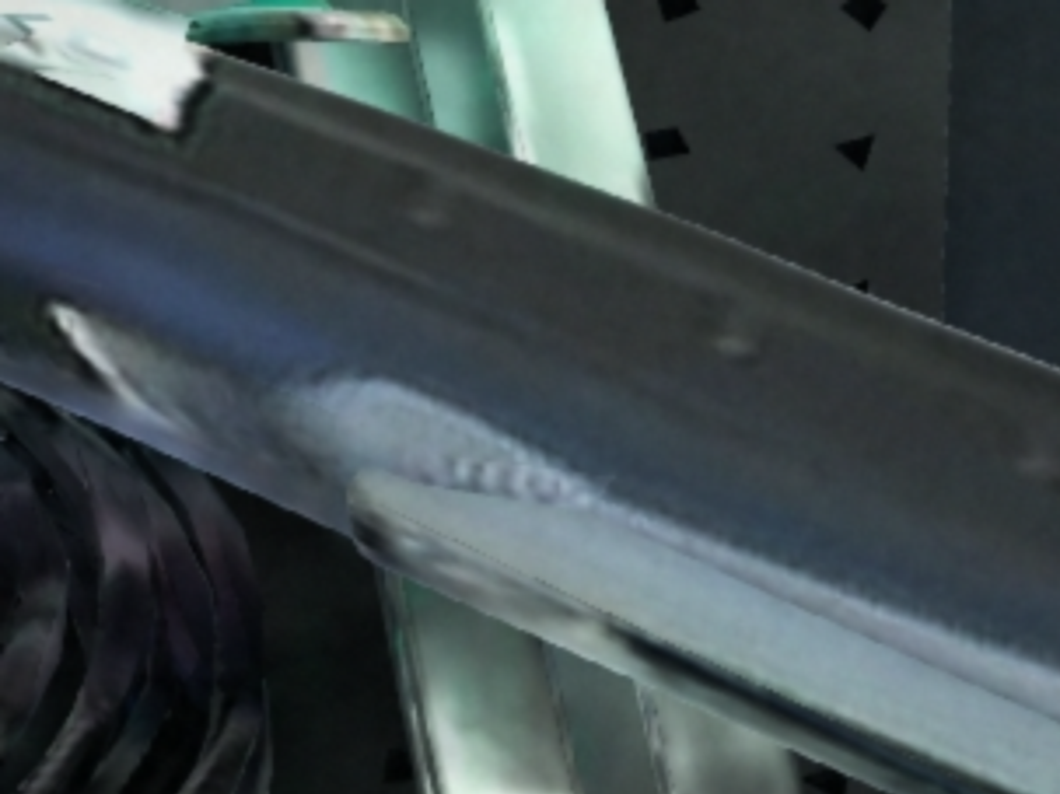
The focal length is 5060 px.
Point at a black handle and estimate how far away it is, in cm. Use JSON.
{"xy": [547, 344], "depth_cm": 53.2}
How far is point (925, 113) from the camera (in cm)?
66.9
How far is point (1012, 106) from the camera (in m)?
0.685
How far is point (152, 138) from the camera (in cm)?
52.6
